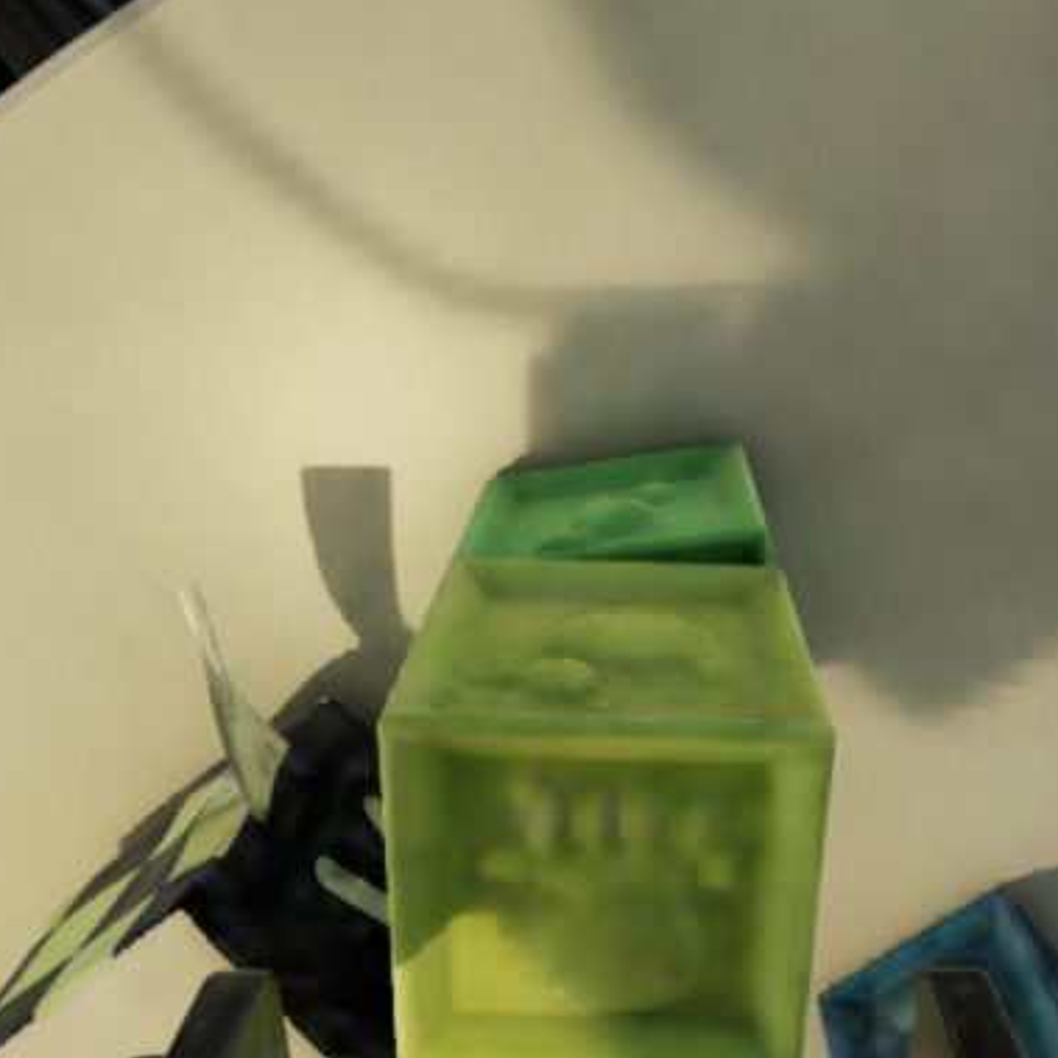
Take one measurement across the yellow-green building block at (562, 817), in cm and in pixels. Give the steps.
Real span ≈ 5.3 cm
Edge pixels: (382, 812), (826, 826)
Span in the image = √((826 - 382)² + (826 - 812)²) = 444 px
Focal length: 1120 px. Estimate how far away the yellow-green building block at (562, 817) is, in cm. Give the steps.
Depth = focal length × real span / span in the image = 1120 × 5.3 / 444 = 13.4 cm
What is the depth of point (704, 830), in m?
0.14
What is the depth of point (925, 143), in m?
0.21
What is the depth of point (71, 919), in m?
0.23
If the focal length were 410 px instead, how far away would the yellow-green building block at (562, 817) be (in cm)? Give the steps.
Depth = focal length × real span / span in the image = 410 × 5.3 / 444 = 4.9 cm
